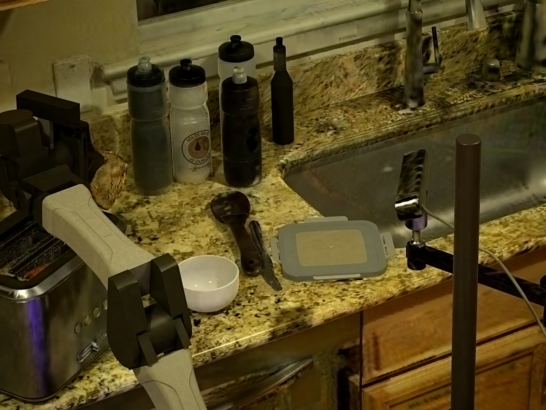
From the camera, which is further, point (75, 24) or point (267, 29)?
point (267, 29)

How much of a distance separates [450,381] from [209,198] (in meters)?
0.547

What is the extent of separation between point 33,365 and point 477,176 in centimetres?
77.2

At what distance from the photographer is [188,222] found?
8.256 feet

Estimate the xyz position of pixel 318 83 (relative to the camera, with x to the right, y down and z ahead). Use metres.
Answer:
(0.091, -0.247, 2.868)

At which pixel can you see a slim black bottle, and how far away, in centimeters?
(286, 125), 274.2 centimeters

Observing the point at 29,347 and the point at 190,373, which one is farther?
the point at 29,347

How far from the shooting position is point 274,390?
2267 mm

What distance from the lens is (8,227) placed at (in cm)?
212.7

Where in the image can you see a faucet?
(415,73)

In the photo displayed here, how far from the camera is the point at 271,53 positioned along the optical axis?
278.1 cm

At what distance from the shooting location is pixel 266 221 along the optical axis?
251.2 cm

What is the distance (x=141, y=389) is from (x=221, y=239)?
1.223 feet

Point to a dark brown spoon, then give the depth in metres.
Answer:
(234,205), 2.542 metres

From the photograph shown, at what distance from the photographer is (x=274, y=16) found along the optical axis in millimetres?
2813

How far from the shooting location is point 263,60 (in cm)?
278.0

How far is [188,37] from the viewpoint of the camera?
2732mm

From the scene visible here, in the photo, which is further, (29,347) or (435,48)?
(435,48)

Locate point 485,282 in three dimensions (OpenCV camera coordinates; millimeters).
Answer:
(293, 107, 1952)

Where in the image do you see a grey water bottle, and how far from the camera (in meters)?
(155, 129), 2.535 meters

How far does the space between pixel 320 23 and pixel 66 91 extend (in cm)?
53.2
